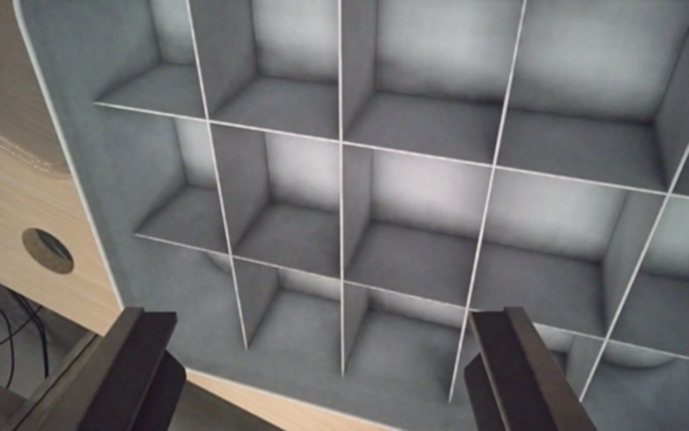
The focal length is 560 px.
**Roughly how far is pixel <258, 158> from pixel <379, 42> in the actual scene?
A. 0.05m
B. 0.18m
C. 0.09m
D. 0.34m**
C

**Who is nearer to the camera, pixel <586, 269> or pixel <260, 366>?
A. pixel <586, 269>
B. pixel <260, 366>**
A

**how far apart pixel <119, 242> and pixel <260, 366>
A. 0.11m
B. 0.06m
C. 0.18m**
A

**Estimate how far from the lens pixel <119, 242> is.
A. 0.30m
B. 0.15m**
A

